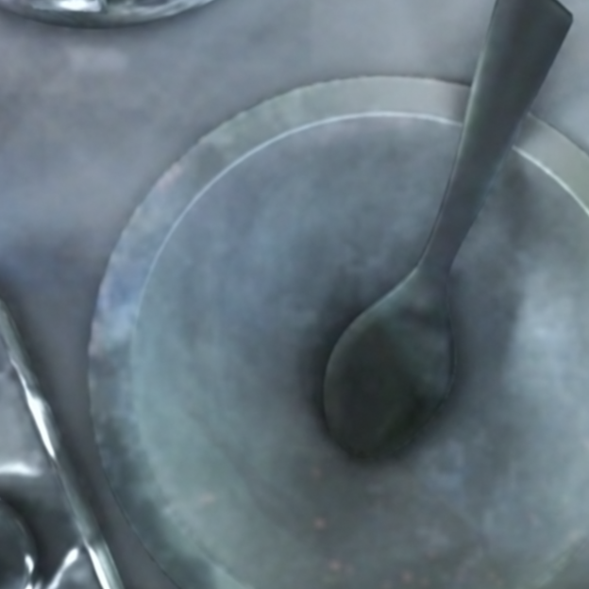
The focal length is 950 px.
Where along the depth axis is the grey utensil near <408, 330>, counting from the camera (cm)? Just the number.

29.9

Which object, pixel <412, 255> or pixel <34, 318>, has more distance to the camera?

pixel <412, 255>

Compared with pixel <315, 251>, is pixel <244, 571> closer to the camera?

yes

Could you work out the distance between pixel <109, 118> and the grey utensil near <408, 330> (cm)? Just the number.

11.0

Estimate the real-world distance between pixel <412, 255> and pixel <244, 571>. In cm, please. Just the number.

12.0

